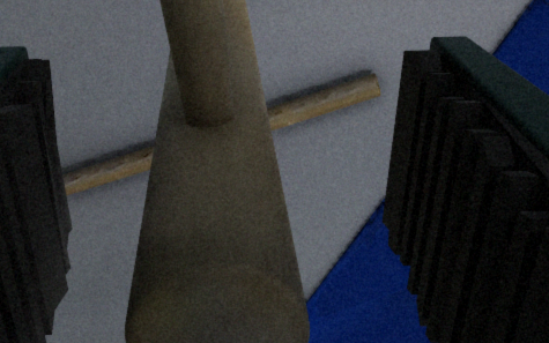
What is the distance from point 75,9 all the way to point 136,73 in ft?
0.180

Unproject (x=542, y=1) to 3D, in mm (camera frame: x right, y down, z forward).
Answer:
(163, -102, 426)

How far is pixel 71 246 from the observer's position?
0.502 metres

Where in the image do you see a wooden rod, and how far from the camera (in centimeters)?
[284, 116], 44.0 centimeters

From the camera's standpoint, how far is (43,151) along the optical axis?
0.067 meters

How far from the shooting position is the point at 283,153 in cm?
47.1

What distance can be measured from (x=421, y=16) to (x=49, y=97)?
38.9 centimetres

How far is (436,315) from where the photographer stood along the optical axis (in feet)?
0.208

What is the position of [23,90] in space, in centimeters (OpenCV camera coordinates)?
(-2.5, -0.8, 6.4)

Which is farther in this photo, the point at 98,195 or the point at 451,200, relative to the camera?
the point at 98,195

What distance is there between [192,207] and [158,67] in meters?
0.394

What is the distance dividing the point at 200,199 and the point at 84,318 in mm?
521

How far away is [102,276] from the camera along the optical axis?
51.7 centimetres

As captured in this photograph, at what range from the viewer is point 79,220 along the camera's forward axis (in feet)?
1.609

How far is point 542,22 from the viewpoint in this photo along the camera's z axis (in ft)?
1.417

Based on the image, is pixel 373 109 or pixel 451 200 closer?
pixel 451 200

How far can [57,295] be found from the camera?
0.068 meters
